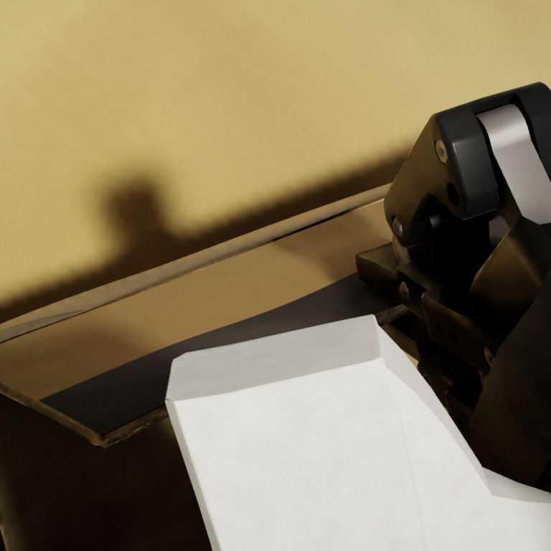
Q1. What's the camera depth reading for the point at column 29, row 54?
A1. Its depth is about 31.2in.

Q2. Could you estimate how far the point at column 62, row 171 is from the camera?
A2. It's roughly 31.3in from the lens.

Q3. What's the distance to the point at column 473, row 335 from the camera position?
A3. Close to 16.5in.

Q4. How far does the point at column 264, row 78 lie from the point of view of this shot?
A4. It's about 33.3in away.

Q5. Which one is more in the foreground, the point at column 426, row 50 or the point at column 74, row 356?
A5. The point at column 74, row 356 is the nearer one.

Q6. Any idea how far the point at column 426, row 50 is from the point at column 62, row 171?
A6. It's about 7.6in.

Q7. quick q: the point at column 257, row 285 under 13in from the cam? (yes/no)
A7. No

